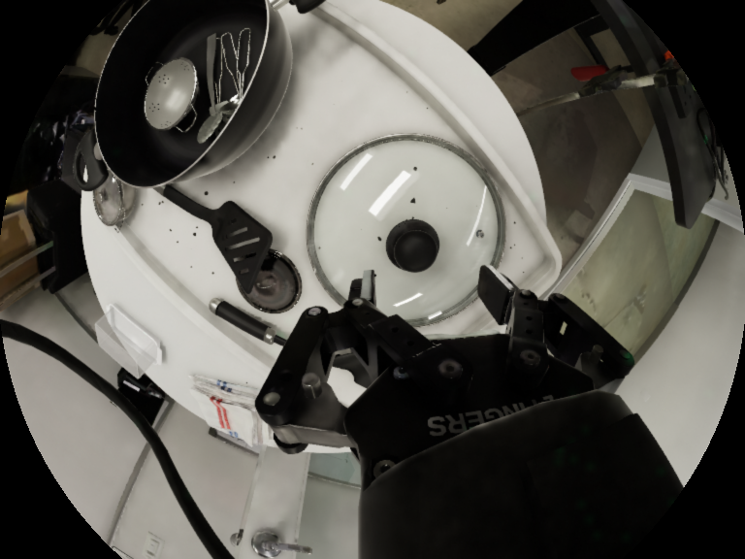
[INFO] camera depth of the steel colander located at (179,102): 8.5 inches
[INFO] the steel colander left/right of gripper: left
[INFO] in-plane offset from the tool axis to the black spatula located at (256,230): 6.5 inches to the left; 0.3 inches up
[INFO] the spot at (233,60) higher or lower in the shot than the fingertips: higher
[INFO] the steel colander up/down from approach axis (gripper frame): 7.5 inches up
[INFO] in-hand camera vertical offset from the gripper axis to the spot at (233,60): 9.0 inches up
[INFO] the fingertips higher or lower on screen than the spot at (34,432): higher
